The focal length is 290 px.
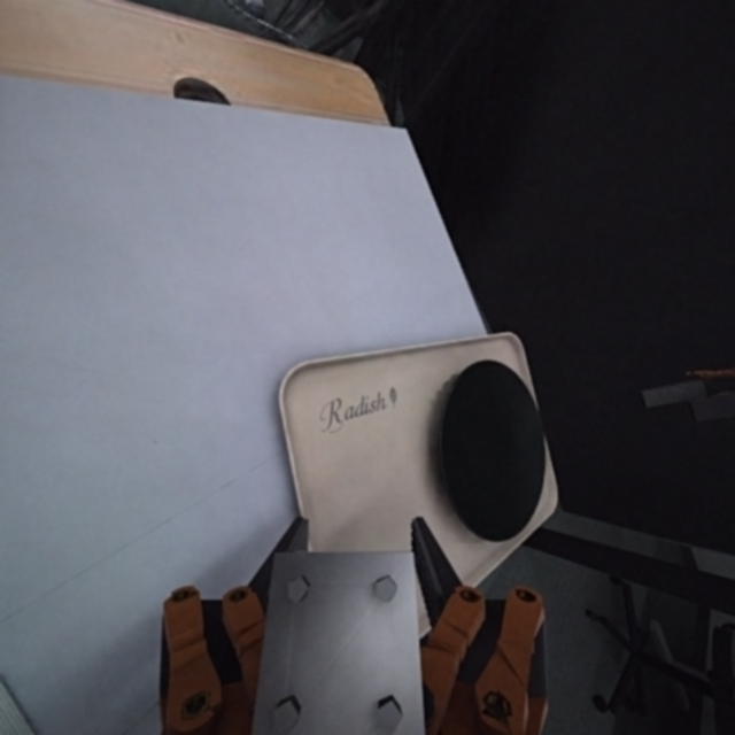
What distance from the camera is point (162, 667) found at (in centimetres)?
9.2

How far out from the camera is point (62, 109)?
0.198 meters

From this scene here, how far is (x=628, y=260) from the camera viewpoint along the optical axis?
849mm

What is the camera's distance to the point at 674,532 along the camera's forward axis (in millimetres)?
1031

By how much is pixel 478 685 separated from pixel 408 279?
1.107ft

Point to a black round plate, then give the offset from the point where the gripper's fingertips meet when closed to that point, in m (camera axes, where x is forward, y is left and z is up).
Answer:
(485,479), offset (0.175, -0.145, -0.036)

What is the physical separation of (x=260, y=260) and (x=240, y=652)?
25.3cm

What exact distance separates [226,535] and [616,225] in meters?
1.133

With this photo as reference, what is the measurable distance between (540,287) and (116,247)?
3.936 ft

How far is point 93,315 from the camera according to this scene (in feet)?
0.619

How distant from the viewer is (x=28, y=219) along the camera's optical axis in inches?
7.07

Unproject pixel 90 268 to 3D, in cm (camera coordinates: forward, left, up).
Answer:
(19.2, 18.1, 6.5)

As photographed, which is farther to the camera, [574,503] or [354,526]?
[574,503]

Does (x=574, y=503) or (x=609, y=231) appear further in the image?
(x=574, y=503)

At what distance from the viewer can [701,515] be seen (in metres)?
0.958

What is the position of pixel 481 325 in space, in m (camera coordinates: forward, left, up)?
(0.420, -0.164, 0.060)

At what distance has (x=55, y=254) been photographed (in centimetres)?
18.4

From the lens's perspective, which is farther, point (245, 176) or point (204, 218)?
point (245, 176)
